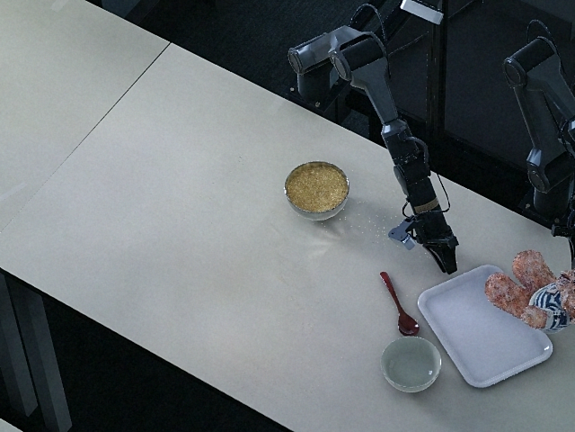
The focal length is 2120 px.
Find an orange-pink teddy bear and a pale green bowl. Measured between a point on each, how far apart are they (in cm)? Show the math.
Orange-pink teddy bear: pixel (533, 306), depth ≈ 415.2 cm
Pale green bowl: pixel (408, 355), depth ≈ 430.1 cm
Gap across the image ≈ 25.8 cm
Depth gap = 430.1 − 415.2 = 14.9 cm
Straight-line distance = √(gap across the image² + depth gap²) = √(25.8² + 14.9²) = 29.8 cm
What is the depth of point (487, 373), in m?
4.283
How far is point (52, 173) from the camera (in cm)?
463.2
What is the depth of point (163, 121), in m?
4.704
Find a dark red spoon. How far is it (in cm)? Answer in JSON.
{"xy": [410, 328], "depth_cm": 435.1}
